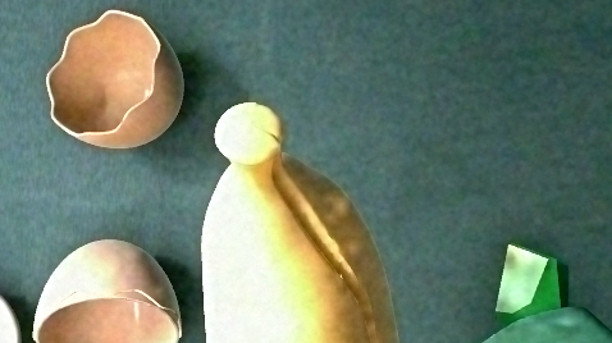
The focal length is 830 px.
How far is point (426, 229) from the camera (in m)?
0.262
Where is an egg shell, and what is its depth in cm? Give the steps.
Position in the image: (117, 73)
Opposite edges: (87, 141), (150, 23)
Size in pixels = √((150 - 87)² + (141 - 23)²) = 134 px
Actual size ≈ 4.1 cm
Depth = focal length · actual size / size in pixels = 830 · 4.1 / 134 = 25.4 cm
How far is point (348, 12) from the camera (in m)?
0.274
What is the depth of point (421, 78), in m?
0.267
